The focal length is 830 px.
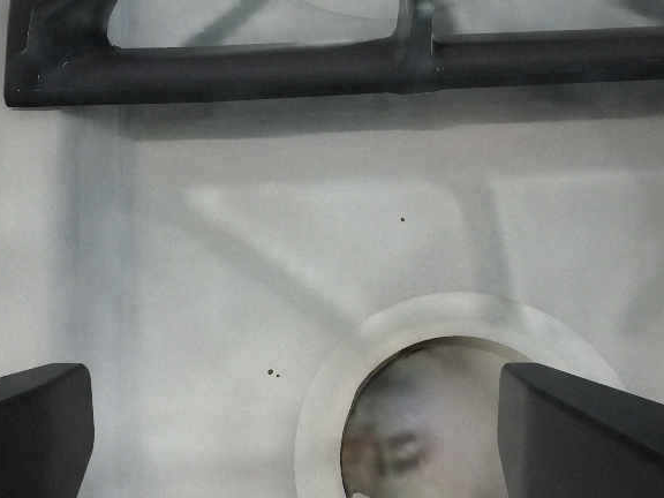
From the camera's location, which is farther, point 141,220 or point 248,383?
point 141,220

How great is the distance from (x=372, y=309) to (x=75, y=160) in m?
0.105

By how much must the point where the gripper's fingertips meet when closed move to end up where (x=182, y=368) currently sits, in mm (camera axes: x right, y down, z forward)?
(-42, 18, 162)

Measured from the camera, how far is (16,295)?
0.241 meters

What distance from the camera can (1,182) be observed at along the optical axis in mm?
255

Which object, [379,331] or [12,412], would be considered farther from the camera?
[379,331]

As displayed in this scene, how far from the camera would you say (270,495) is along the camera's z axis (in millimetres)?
244

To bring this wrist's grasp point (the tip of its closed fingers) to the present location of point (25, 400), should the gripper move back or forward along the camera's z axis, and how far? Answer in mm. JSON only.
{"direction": "back", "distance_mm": 20}

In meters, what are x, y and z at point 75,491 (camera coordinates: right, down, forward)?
(-0.028, 0.026, 0.091)

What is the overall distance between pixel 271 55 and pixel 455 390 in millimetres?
120

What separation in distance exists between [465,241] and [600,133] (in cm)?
6.8

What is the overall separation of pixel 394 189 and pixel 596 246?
0.071 metres

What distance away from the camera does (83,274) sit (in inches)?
9.94

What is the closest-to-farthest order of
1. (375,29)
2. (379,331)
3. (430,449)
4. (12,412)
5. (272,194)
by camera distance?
(12,412), (430,449), (379,331), (272,194), (375,29)

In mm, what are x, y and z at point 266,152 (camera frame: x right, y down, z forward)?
(-23, -34, 292)

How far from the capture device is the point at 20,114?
0.265m

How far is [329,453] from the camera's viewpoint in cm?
24.2

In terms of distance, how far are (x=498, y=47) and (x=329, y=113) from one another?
0.064m

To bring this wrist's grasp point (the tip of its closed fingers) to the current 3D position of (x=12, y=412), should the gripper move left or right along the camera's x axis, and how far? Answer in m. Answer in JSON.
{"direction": "left", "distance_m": 0.025}

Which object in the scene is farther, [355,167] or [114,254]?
[355,167]

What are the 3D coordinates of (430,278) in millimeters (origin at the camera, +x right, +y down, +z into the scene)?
(32, 10, 274)

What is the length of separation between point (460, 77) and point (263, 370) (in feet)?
0.370

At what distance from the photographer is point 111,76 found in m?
0.262

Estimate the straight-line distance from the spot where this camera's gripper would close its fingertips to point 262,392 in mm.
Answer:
162

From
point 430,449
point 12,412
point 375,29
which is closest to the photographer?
point 12,412

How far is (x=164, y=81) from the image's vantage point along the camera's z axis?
0.860 ft

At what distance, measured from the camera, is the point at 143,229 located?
0.911 feet
